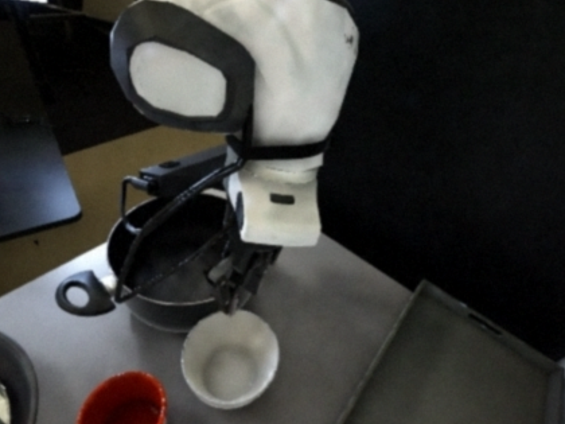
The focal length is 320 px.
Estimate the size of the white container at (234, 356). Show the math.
Actual size ≈ 13.1 cm
Edges: (195, 393), (266, 322)
Size in pixels = √((266 - 195)² + (393 - 322)²) = 100 px
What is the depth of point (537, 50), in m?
0.437
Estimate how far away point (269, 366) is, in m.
0.461
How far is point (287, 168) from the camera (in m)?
0.268
